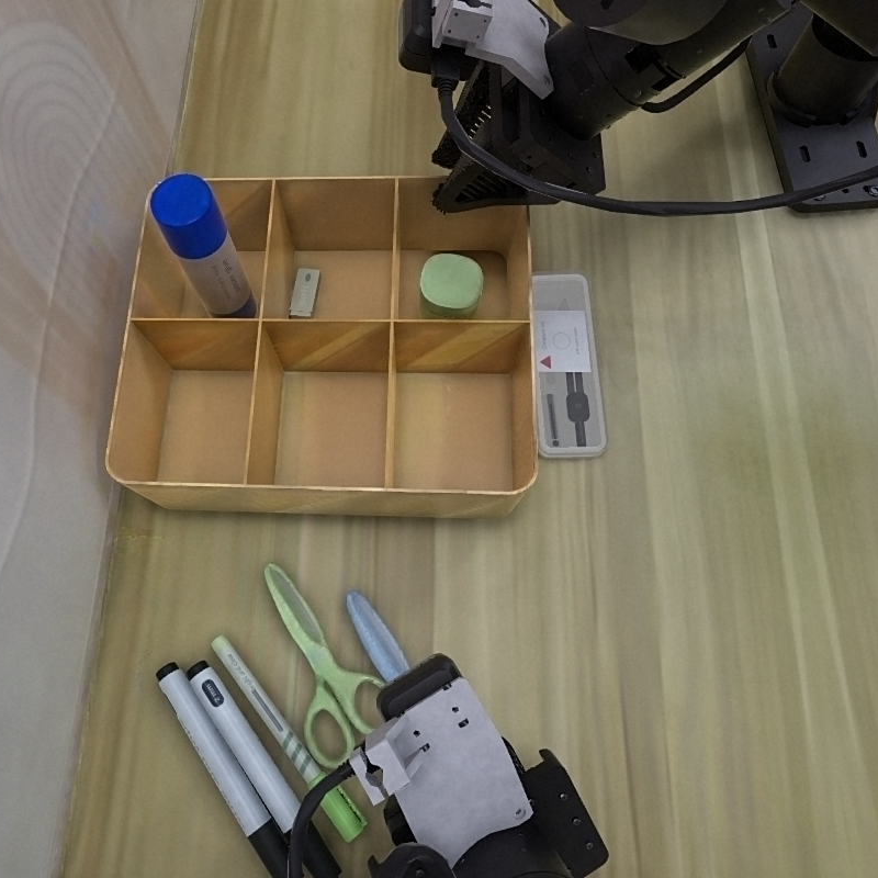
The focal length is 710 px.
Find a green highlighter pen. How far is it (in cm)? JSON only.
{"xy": [305, 761], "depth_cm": 42.0}
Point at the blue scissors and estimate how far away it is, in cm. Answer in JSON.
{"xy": [361, 611], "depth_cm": 45.1}
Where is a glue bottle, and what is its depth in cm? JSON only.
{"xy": [222, 269], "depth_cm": 45.1}
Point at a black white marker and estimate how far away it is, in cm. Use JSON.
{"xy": [207, 679], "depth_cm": 43.5}
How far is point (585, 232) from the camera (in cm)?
53.6
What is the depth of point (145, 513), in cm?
49.0
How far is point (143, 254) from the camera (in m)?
0.464
